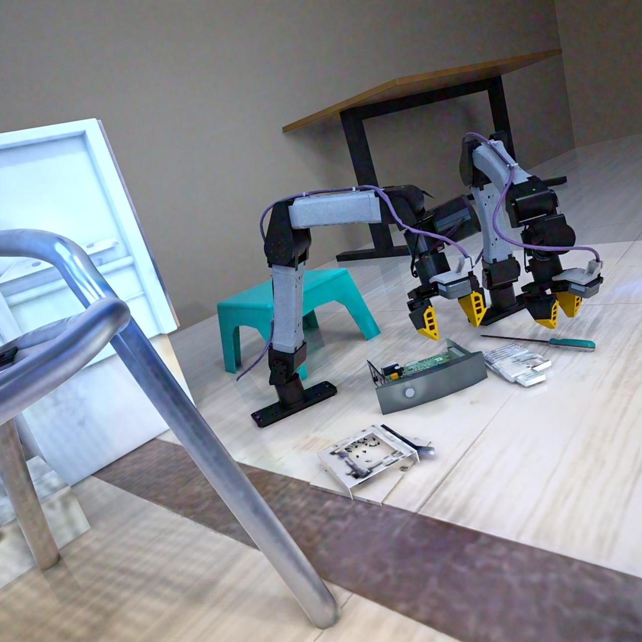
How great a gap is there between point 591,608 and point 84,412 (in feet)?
3.331

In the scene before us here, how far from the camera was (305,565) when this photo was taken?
590 millimetres

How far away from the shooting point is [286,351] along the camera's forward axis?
1102mm

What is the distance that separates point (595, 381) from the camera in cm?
92.5

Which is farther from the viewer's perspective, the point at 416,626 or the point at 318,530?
the point at 318,530

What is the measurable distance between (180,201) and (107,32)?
0.694m

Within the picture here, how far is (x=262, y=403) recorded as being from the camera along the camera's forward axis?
4.139ft

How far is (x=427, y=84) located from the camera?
2.317 m

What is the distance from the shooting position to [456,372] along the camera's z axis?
1.025 meters

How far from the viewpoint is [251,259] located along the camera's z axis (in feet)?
8.218

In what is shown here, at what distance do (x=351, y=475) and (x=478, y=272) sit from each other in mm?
1176

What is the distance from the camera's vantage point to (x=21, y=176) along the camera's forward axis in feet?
3.406

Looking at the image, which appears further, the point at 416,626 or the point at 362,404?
the point at 362,404

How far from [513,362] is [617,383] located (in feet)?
0.632

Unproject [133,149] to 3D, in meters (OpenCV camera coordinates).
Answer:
(-0.770, -0.706, 2.120)

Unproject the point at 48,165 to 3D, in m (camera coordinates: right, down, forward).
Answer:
(-0.565, -0.322, 1.070)

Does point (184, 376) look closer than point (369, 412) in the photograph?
No

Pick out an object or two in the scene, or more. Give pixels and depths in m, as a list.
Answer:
- metal chair [62,344]: 0.430 m
- teal handled screwdriver [570,345]: 1.056 m
